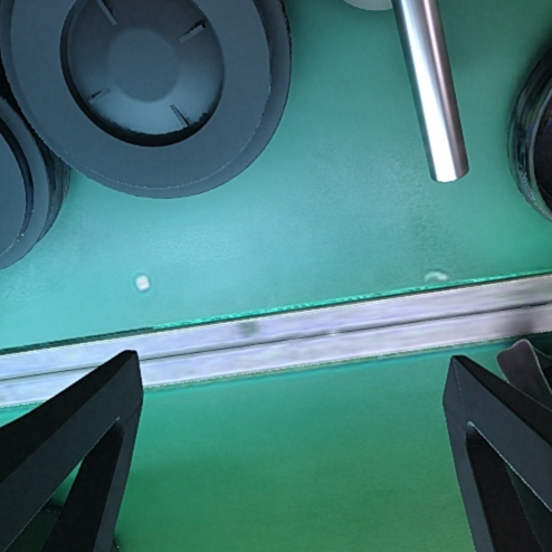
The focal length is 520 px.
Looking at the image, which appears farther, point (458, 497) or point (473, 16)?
point (458, 497)

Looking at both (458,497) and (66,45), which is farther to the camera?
(458,497)

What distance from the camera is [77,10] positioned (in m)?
0.212

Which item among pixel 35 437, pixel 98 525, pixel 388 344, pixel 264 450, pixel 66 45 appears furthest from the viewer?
pixel 264 450

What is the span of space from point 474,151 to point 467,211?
0.125 ft

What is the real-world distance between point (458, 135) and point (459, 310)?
0.493 feet

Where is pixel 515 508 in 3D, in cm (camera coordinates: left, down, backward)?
(-4.4, 4.3, -9.7)

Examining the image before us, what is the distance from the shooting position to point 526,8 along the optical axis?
252 millimetres

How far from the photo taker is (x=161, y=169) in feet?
0.788

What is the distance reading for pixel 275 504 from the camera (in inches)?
18.27

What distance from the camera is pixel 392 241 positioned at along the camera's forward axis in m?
0.325

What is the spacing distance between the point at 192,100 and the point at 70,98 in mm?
54

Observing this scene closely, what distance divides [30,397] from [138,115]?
10.36 inches

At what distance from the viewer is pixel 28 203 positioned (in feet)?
0.895

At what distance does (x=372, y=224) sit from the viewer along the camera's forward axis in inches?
12.55

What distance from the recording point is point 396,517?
0.468 metres

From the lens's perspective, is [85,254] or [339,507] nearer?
[85,254]

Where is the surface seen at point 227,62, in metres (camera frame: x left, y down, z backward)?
(0.021, -0.091, -0.215)

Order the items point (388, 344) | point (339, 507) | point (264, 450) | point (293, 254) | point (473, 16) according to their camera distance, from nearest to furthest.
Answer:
1. point (473, 16)
2. point (293, 254)
3. point (388, 344)
4. point (264, 450)
5. point (339, 507)

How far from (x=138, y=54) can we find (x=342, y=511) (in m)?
0.409

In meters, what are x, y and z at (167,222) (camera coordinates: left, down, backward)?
(0.068, -0.034, -0.323)

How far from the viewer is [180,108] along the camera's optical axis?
230mm

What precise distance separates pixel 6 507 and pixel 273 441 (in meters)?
0.374
